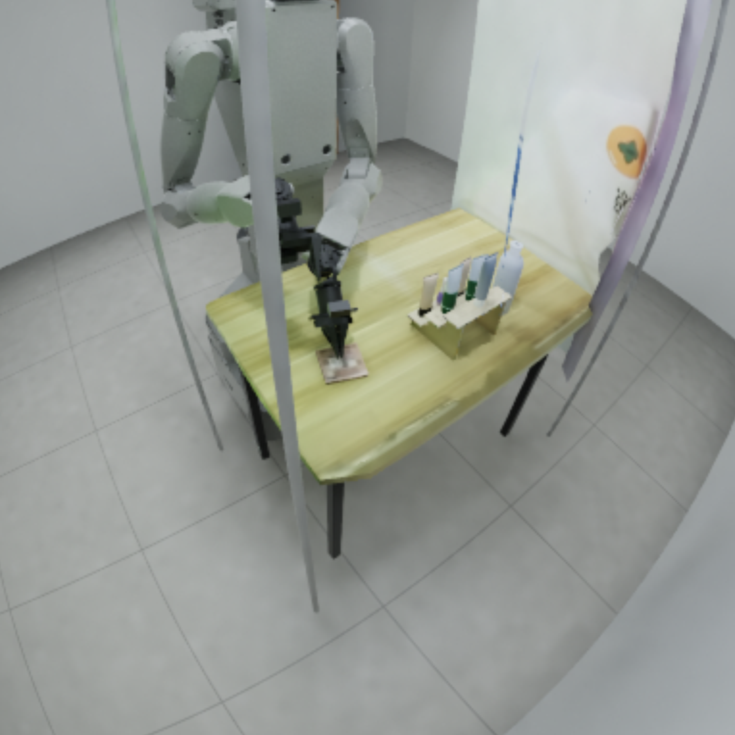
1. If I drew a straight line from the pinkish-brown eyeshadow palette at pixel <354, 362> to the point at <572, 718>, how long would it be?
roughly 1.057 meters
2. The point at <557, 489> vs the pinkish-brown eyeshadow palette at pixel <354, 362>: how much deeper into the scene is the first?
roughly 0.623 meters
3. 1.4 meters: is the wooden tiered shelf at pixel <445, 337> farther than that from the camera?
no
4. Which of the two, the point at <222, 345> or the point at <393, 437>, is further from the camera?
the point at <222, 345>
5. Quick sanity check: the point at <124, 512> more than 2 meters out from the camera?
no
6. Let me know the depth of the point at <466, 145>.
roughly 1.401 meters
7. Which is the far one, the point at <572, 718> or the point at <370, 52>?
the point at <370, 52>
